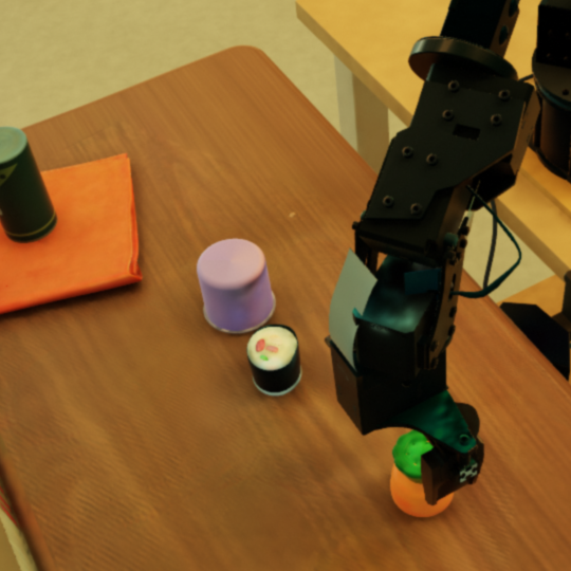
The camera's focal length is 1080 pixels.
> Can you estimate how wide the cup actually is?
A: 8.5cm B: 16.0cm C: 4.5cm D: 2.4cm
C
> Give the depth of the orange folded cloth relative to the camera.
A: 26.5cm B: 129.4cm C: 76.3cm D: 45.0cm
C
